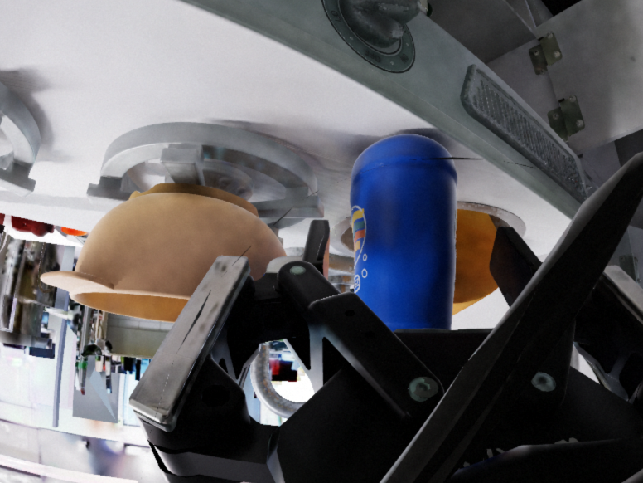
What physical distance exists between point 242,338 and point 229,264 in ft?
0.072

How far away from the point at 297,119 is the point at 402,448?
0.467 ft

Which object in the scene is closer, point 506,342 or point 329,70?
point 506,342

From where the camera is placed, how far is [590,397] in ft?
0.230

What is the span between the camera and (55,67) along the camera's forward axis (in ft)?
0.420

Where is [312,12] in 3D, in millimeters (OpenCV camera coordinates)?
(-5, -94, 146)

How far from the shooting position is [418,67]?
0.183 m

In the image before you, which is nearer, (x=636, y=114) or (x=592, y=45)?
(x=636, y=114)

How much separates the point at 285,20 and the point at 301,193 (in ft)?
0.313

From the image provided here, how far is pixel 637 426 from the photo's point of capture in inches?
2.38

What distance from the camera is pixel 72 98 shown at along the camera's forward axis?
14.9cm

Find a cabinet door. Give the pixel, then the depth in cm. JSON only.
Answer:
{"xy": [635, 57], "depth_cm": 27.5}

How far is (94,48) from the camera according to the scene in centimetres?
12.1

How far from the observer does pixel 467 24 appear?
1.307 ft

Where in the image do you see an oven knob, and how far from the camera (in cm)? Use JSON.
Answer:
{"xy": [384, 27], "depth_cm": 15.8}

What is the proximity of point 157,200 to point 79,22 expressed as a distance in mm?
82

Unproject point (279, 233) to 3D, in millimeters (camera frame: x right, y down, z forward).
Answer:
(-34, -6, 327)

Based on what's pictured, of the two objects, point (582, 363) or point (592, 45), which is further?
point (592, 45)

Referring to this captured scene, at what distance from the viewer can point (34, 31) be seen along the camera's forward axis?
0.107m
